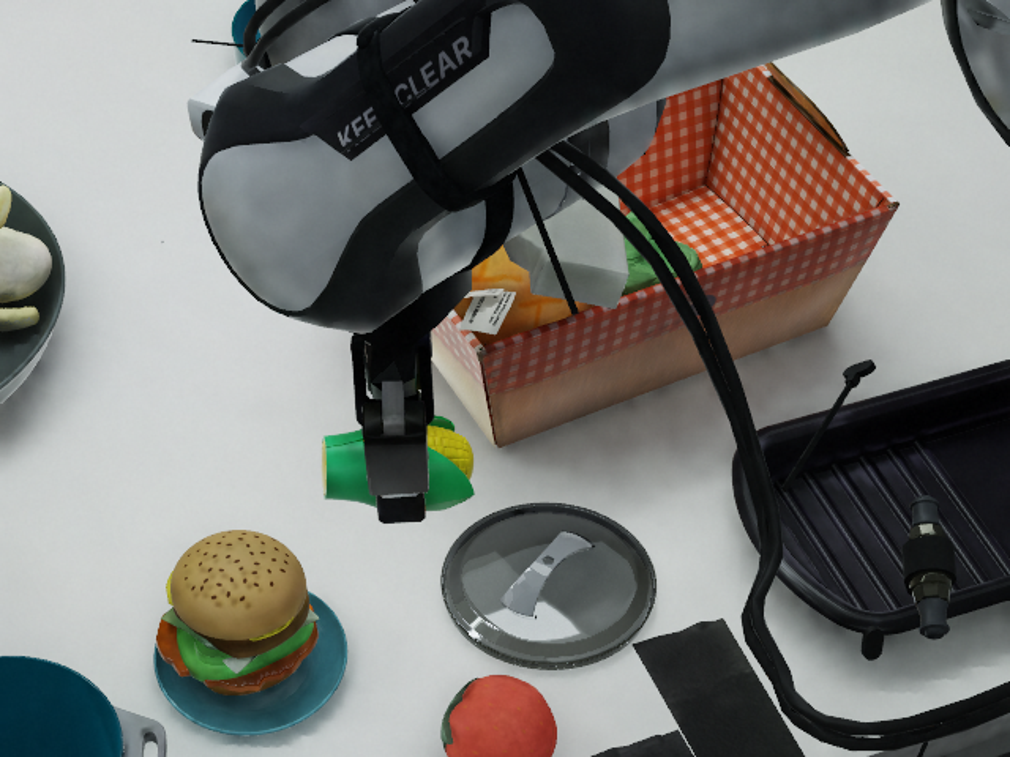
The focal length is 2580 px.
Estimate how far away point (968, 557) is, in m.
1.352
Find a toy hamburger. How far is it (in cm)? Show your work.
Position in the image: (259, 598)
Edge pixels: (237, 529), (237, 695)
Span in the image = 695 - 529 = 166 px
Physical span ≈ 8.1 cm
Distance = focal length * physical span / span in the image = 2580 * 8.1 / 166 = 125.9 cm
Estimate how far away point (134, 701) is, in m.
1.277
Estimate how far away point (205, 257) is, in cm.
151.7
